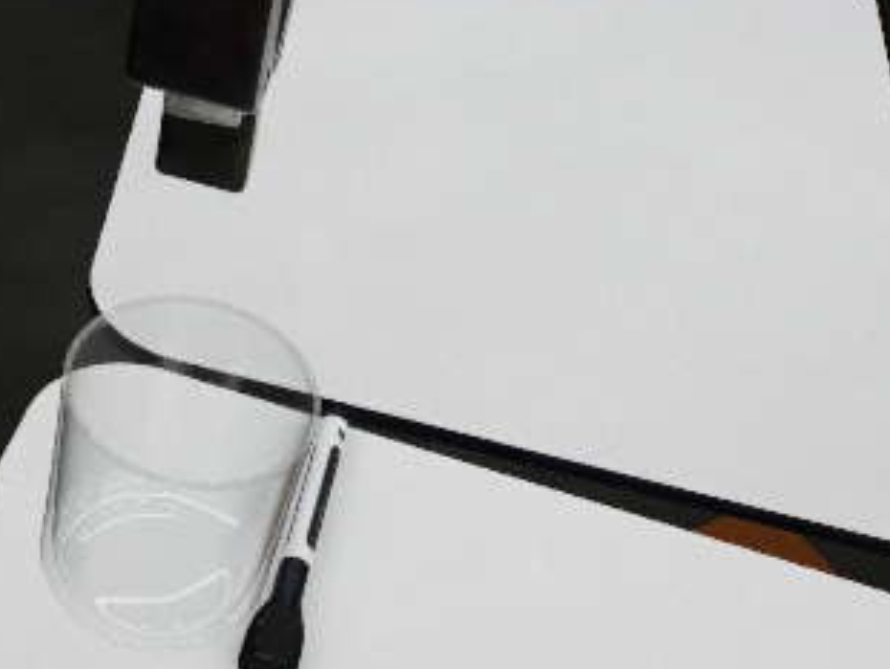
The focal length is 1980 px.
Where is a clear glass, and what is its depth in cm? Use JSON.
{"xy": [190, 417], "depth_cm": 68.2}
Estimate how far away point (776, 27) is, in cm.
100.5
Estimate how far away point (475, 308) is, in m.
0.804
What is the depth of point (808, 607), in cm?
71.2
